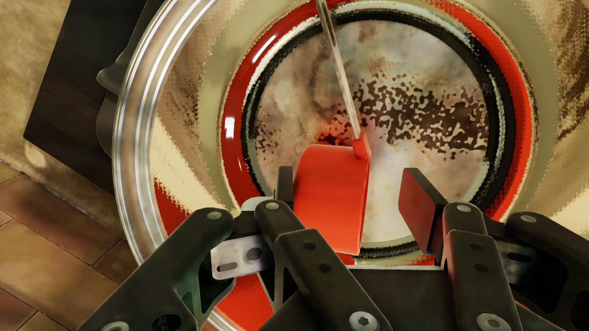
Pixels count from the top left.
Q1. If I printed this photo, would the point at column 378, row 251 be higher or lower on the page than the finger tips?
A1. Lower

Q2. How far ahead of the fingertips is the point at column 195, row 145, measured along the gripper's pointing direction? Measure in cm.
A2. Around 1.0 centimetres

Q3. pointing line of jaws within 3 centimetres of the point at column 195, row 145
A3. No

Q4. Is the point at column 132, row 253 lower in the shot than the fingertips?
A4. Yes

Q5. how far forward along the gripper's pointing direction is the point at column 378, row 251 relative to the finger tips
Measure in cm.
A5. Around 2.6 centimetres

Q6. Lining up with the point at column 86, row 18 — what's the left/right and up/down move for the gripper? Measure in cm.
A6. Left: 16.9 centimetres, then up: 7.1 centimetres

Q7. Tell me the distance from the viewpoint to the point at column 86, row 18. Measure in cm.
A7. Around 26.2 centimetres

